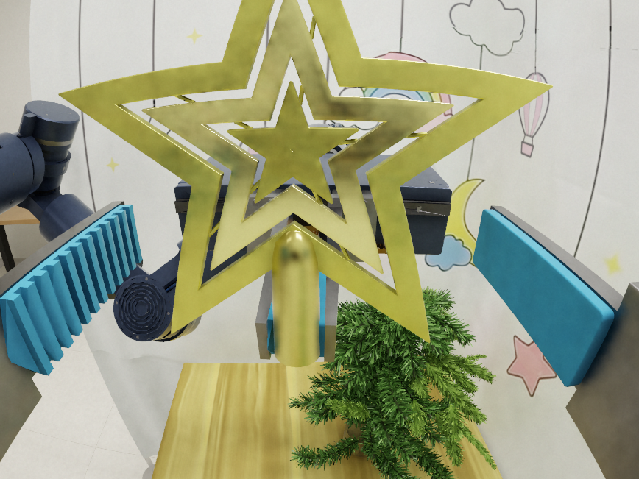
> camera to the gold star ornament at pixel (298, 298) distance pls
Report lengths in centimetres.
About 9.9 centimetres from the camera.
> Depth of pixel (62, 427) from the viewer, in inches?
44.3 inches or so.
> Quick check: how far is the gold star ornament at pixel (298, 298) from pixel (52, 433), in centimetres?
Best guess: 176.3 centimetres.
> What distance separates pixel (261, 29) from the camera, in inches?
Looks like 3.0 inches.
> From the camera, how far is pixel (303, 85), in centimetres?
It's 8.2 centimetres away.
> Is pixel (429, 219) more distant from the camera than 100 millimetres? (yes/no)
yes
